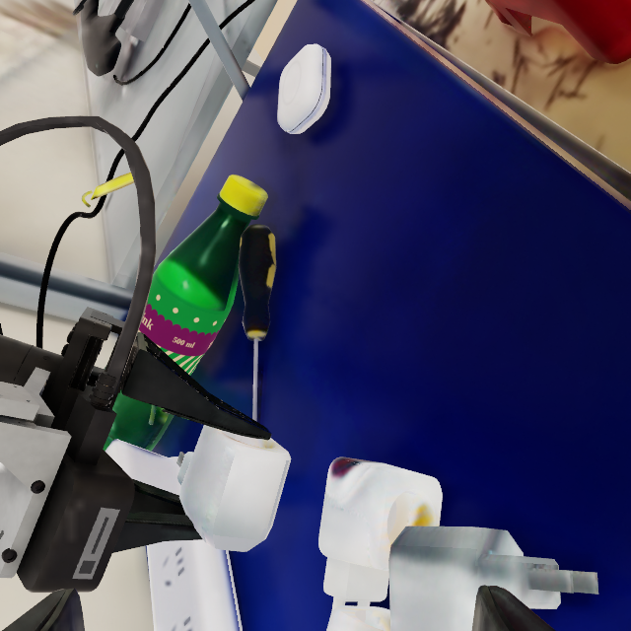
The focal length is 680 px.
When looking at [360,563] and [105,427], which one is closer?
[105,427]

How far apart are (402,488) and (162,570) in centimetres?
21.3

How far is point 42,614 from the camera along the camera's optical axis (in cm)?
8.5

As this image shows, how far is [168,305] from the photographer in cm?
46.8

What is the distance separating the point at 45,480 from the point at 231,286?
271 mm

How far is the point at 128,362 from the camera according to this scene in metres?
0.280

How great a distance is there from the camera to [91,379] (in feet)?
1.047

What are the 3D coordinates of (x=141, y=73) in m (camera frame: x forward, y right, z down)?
(0.888, -0.228, -0.317)

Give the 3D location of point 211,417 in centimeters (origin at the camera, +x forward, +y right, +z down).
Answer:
(30.7, -4.7, 4.6)

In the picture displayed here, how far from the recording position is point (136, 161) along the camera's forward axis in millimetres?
240

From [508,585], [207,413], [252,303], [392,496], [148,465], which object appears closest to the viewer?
[508,585]

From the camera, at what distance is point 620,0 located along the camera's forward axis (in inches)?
41.65

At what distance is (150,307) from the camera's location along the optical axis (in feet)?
1.558

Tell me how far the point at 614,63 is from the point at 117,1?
0.828m

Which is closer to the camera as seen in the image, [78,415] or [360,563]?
[78,415]

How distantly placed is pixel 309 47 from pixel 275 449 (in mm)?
291

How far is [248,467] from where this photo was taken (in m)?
0.299

